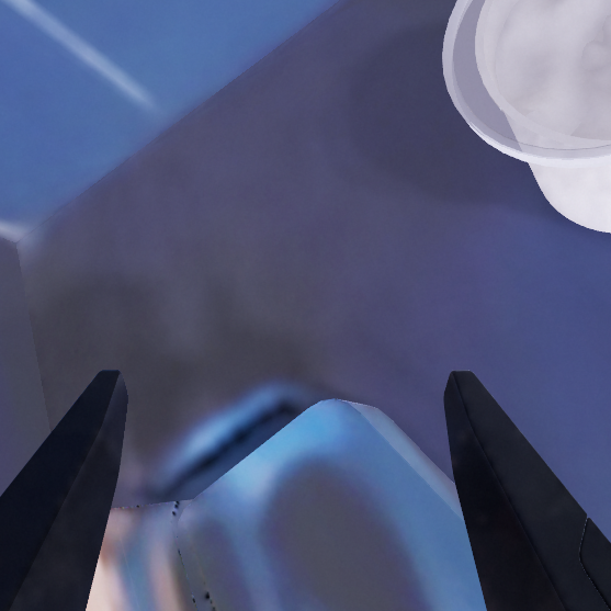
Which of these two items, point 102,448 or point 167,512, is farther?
point 167,512

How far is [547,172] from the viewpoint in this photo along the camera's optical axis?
28.4 centimetres

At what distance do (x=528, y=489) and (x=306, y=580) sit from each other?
0.821 feet

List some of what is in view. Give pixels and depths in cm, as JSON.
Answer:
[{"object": "blue box", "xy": [315, 517], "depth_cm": 32.9}]

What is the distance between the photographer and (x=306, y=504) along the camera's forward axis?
1.092 feet

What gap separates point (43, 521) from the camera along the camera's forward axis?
0.311 ft

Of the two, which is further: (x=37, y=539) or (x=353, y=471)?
(x=353, y=471)

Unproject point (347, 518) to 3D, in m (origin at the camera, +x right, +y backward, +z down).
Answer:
(0.020, -0.322, 0.106)

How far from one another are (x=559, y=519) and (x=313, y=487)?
245 mm

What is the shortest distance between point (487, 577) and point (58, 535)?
0.07 metres

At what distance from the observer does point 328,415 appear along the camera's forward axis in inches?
13.27

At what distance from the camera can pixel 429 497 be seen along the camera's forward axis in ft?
1.01

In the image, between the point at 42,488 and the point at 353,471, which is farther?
the point at 353,471

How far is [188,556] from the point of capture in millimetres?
357

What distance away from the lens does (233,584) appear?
13.46 inches

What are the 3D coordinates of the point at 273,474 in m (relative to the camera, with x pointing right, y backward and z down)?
(-0.018, -0.344, 0.091)

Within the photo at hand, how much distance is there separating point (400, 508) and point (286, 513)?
6.3 cm

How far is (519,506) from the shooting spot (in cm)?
10.0
